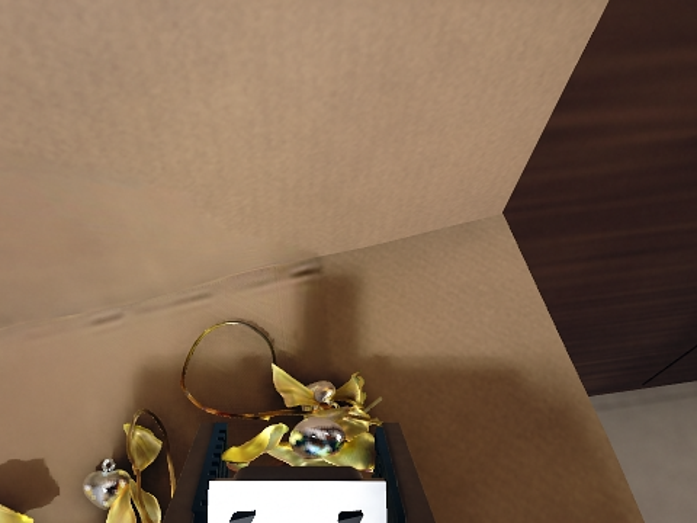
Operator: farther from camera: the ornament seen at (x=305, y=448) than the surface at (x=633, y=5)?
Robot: no
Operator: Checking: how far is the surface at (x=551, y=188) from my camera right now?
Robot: The depth is 45.7 cm.
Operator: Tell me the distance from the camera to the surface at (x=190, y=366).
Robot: About 24.3 cm.
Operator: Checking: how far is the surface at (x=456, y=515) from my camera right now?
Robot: 21.8 cm from the camera.
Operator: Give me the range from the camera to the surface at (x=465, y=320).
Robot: The camera is 27.0 cm from the surface at (x=465, y=320).
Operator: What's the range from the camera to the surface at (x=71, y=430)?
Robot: Around 22.2 cm.
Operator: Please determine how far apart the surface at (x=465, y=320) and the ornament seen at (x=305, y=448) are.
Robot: It comes to 13.1 cm.
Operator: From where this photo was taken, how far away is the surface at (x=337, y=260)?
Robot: Maybe 28.4 cm.
